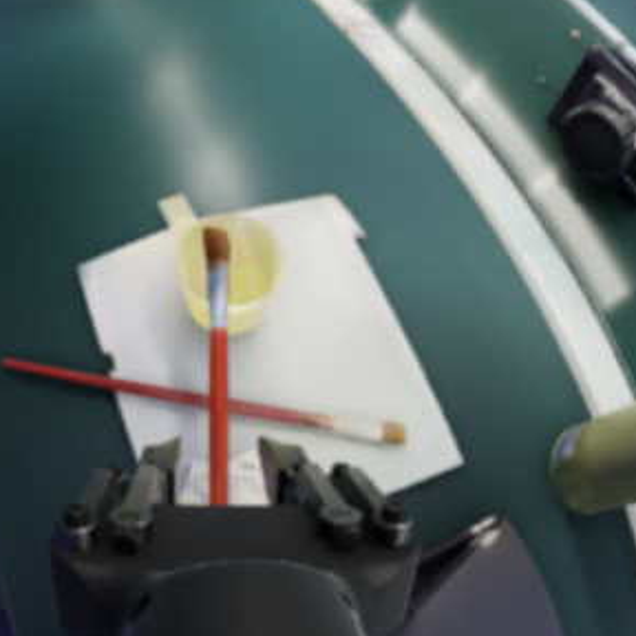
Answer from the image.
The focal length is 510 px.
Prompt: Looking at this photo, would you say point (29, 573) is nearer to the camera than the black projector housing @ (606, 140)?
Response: Yes.

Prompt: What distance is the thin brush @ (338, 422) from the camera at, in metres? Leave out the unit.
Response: 0.294

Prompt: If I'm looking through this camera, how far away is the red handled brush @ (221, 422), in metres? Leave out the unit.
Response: 0.239

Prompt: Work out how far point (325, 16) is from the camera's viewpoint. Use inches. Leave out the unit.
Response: 19.6

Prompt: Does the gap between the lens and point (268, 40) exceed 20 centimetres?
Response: Yes.

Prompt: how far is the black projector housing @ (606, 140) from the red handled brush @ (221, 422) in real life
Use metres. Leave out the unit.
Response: 0.390

